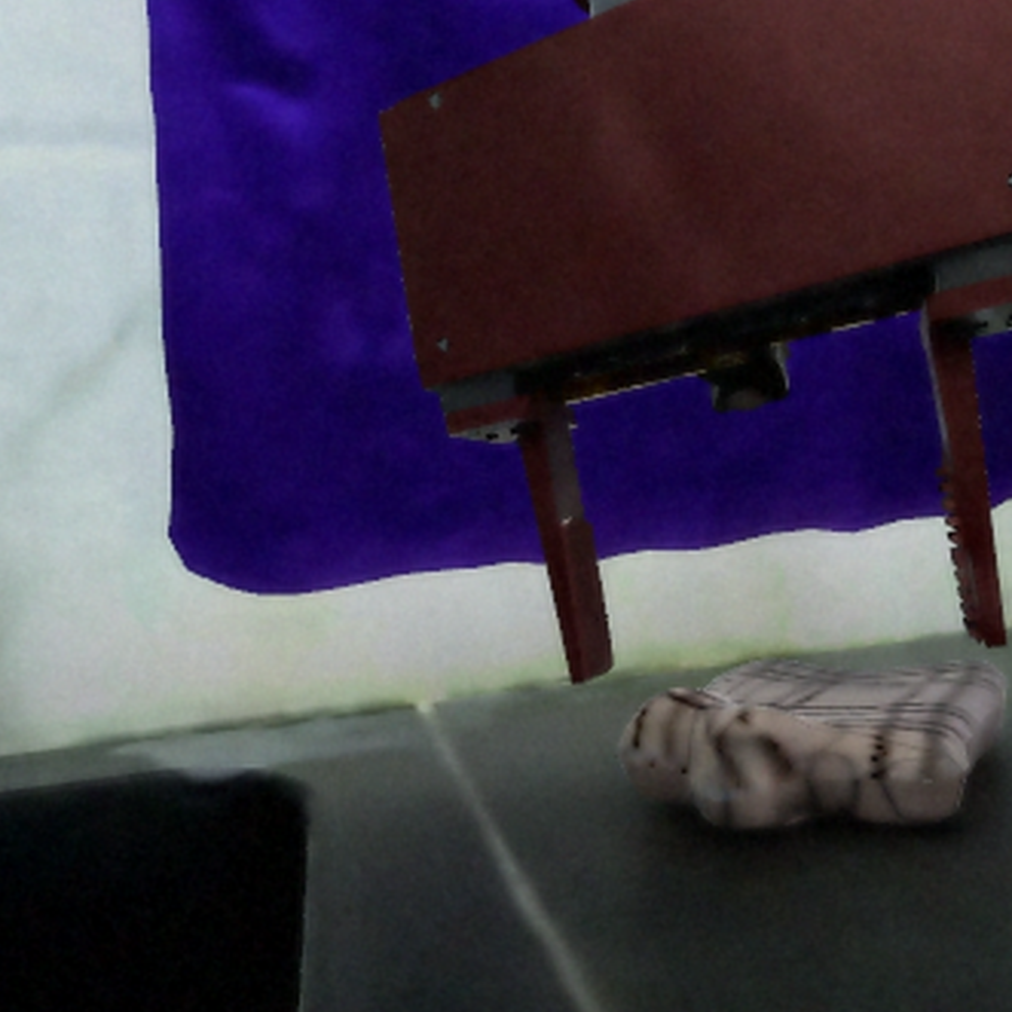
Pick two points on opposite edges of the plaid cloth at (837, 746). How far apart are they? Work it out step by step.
Actual span ~ 12.7 cm
Edges: (618, 746), (992, 746)
Span in pixels = 992 - 618 = 374 px
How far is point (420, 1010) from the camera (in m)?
0.17
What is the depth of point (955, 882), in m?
0.20
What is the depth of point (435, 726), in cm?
39.7
